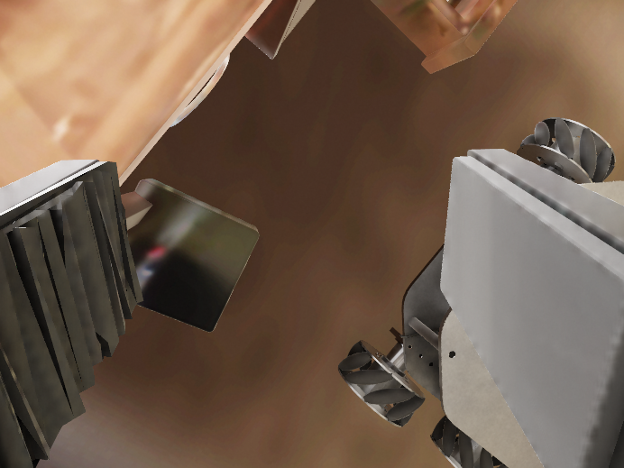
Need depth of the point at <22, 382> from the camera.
about 0.051 metres
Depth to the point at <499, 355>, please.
about 0.061 metres
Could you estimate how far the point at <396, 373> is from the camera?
about 0.900 metres
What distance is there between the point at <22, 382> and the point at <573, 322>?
about 0.060 metres
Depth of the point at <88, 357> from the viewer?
about 0.065 metres
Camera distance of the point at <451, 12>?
about 0.427 metres
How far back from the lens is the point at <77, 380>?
about 0.063 metres
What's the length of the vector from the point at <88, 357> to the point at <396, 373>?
about 0.901 metres
